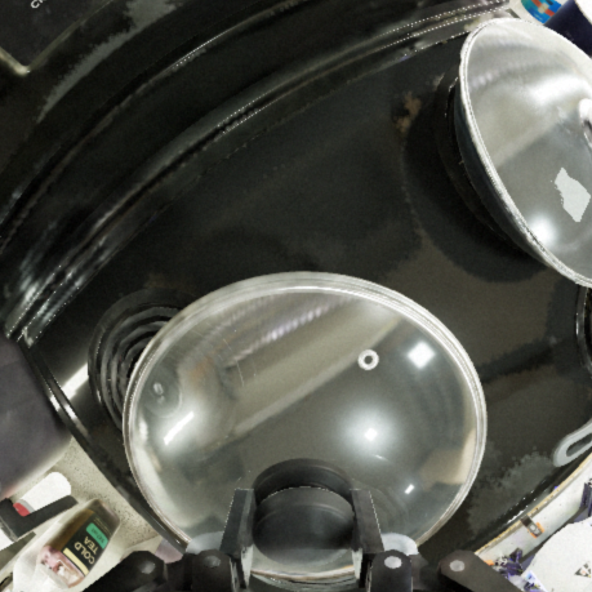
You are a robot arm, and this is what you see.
depth to the spot at pixel column 142, row 329 (cm):
26
the glass lid located at column 221, row 373 vs the bottle located at column 66, row 561 farther:
bottle
the spot at pixel column 351, row 170 distance from viewpoint (cm):
26
the spot at pixel column 101, row 120 depth (from camera) (cm):
17
direct distance the glass lid located at column 221, row 373–the spot at pixel column 137, row 89 (cm):
19
further back: the spot at pixel column 439, row 48 or the spot at pixel column 76, row 27:
spot at pixel column 439, row 48
farther object (the spot at pixel column 137, row 89 | the spot at pixel column 252, row 124):
spot at pixel column 252, row 124
range the bottle located at column 66, row 561 to the spot at pixel column 101, row 120 (cm):
46
